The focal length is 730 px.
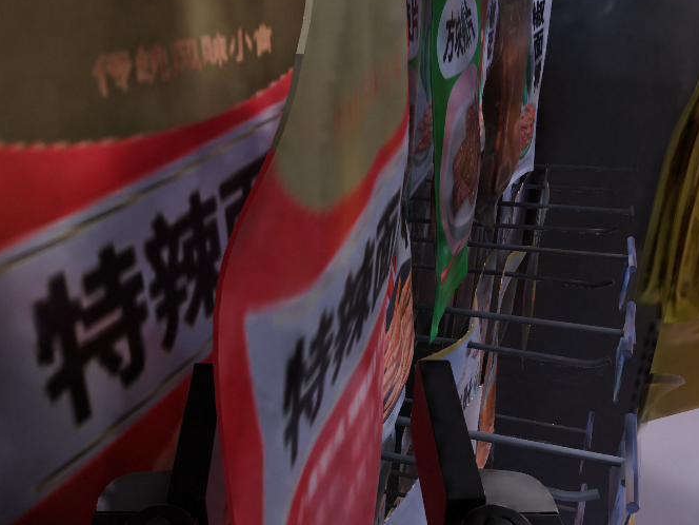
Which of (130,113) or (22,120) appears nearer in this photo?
(22,120)

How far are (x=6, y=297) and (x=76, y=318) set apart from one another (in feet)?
0.05

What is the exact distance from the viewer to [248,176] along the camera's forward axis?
0.18 m

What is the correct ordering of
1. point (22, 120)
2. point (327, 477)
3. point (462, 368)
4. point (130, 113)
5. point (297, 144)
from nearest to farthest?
point (297, 144) < point (22, 120) < point (130, 113) < point (327, 477) < point (462, 368)

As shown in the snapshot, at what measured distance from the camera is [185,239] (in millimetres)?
152

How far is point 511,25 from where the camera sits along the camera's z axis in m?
0.59

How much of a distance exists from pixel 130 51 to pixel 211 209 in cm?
4.2

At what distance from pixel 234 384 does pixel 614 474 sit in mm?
416

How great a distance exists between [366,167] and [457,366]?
45.9 cm

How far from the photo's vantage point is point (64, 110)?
116mm

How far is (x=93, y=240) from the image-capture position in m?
0.13

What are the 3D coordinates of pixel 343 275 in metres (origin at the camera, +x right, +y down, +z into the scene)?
(-0.001, 0.002, 0.130)

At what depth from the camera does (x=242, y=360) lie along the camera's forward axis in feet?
0.27

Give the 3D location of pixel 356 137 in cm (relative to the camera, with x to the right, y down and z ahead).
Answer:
(0.1, -2.2, 13.0)

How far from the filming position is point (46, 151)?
0.11 meters

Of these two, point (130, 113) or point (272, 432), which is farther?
point (130, 113)

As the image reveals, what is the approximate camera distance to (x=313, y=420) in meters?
0.13
